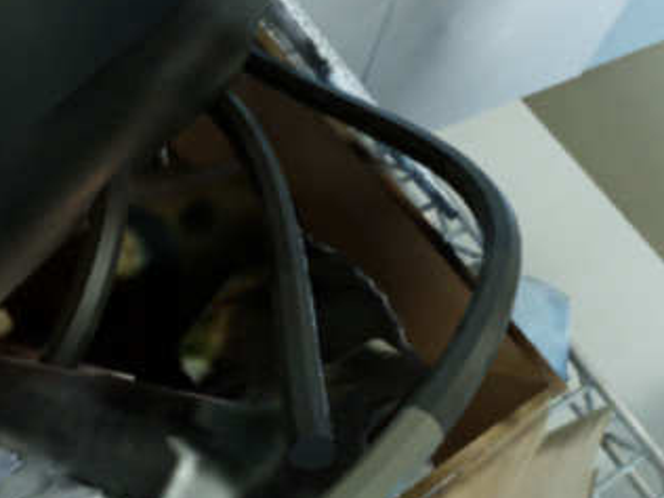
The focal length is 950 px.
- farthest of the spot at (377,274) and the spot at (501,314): the spot at (377,274)
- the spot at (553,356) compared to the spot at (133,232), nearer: the spot at (133,232)
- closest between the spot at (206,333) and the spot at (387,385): the spot at (387,385)
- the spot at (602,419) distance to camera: 222 mm
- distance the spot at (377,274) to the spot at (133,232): 66 mm
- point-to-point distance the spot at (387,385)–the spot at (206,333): 50 mm
